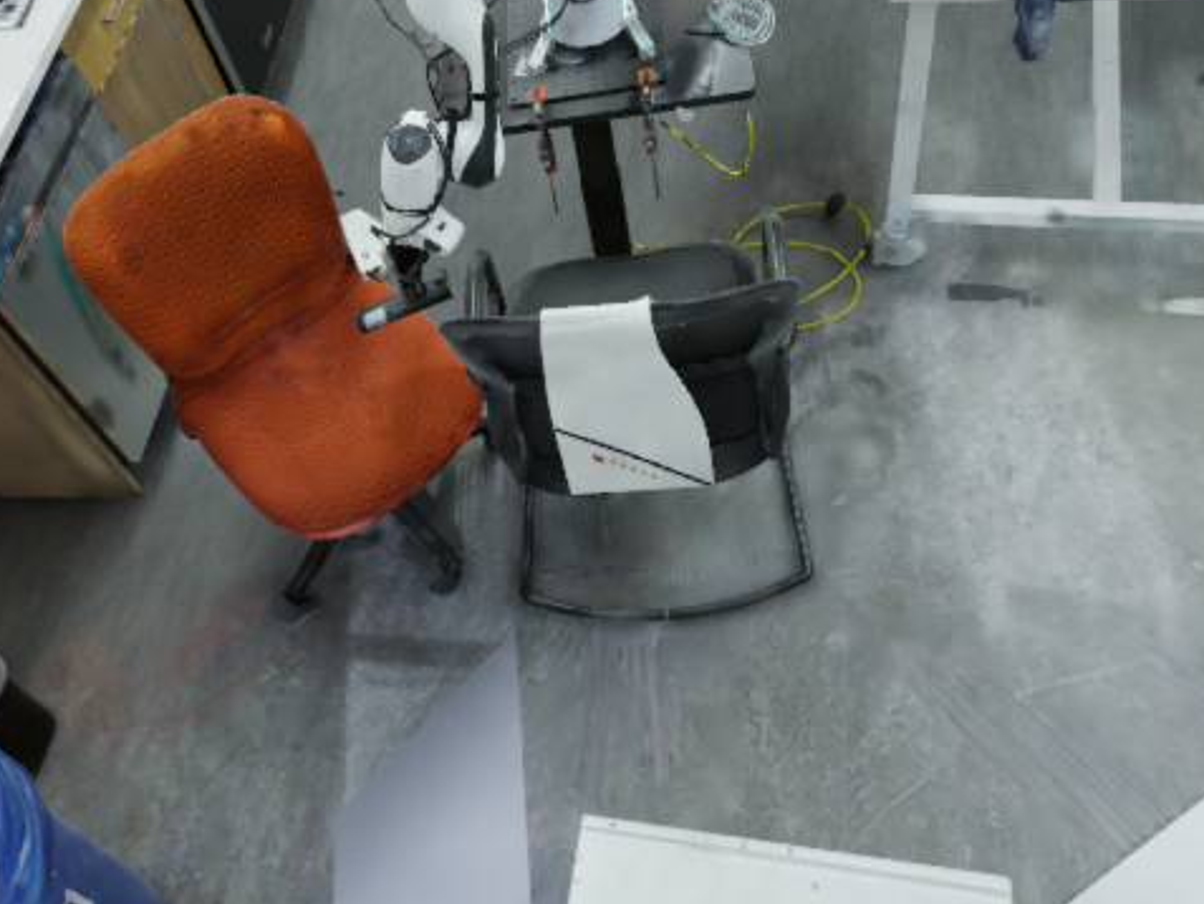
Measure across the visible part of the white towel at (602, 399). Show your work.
Physical size ≈ 21.1 cm
Endpoints: (550, 407), (686, 389)
Size in pixels = √((686 - 550)² + (407 - 389)²) = 137 px
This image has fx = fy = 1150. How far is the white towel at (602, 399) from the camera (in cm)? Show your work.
Distance from the camera = focal length × physical size / size in pixels = 1150 × 21.1 / 137 = 177.1 cm
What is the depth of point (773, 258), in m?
1.98
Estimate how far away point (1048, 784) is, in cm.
208.8
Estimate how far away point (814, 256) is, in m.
2.84
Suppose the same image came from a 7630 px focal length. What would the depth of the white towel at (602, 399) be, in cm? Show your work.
Distance from the camera = focal length × physical size / size in pixels = 7630 × 21.1 / 137 = 1175.1 cm
